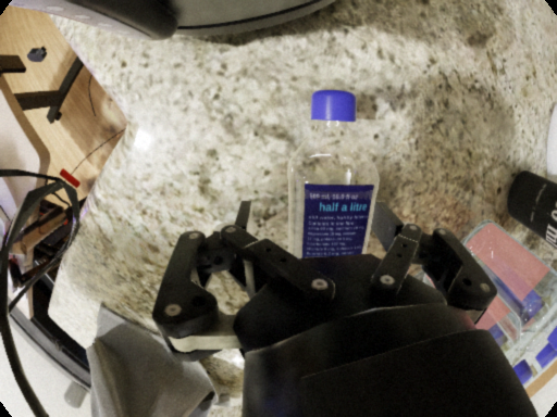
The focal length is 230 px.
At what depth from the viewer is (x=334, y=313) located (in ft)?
0.231

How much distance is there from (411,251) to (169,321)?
99 mm

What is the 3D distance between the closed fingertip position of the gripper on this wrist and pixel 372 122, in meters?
0.089

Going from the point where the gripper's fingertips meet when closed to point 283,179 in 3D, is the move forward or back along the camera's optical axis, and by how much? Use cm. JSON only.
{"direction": "forward", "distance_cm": 2.4}

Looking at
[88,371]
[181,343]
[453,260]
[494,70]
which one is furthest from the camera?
[88,371]

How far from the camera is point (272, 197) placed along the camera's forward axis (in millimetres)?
204

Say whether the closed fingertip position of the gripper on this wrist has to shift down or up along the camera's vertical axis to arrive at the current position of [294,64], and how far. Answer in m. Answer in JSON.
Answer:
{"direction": "up", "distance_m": 0.111}

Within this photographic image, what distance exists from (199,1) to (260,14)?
0.149 ft

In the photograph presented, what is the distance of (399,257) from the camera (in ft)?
0.284

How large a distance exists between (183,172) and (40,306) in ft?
4.390

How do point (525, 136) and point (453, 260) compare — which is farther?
point (525, 136)

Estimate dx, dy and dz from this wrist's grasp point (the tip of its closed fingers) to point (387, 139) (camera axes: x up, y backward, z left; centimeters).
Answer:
(5.8, -0.8, -7.0)

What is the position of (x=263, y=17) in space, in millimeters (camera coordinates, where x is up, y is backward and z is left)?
(125, -116, 10)

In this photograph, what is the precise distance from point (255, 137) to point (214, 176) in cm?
4.9

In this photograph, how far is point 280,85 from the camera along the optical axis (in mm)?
167

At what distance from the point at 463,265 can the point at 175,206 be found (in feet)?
0.740

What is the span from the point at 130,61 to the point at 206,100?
91 mm

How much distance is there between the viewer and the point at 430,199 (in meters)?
0.203

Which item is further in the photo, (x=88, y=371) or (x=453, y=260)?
(x=88, y=371)

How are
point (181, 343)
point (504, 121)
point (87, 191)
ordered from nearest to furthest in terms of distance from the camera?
point (181, 343) → point (504, 121) → point (87, 191)

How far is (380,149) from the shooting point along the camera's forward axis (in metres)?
0.186

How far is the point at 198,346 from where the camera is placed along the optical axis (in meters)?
0.070

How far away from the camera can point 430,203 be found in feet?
0.671

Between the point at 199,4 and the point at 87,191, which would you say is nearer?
the point at 199,4

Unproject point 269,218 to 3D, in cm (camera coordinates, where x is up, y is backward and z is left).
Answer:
(-0.9, -21.2, 0.8)

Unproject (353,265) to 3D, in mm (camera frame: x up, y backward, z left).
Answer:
(-24, -94, -32)

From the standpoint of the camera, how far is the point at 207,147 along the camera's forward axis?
0.613 ft
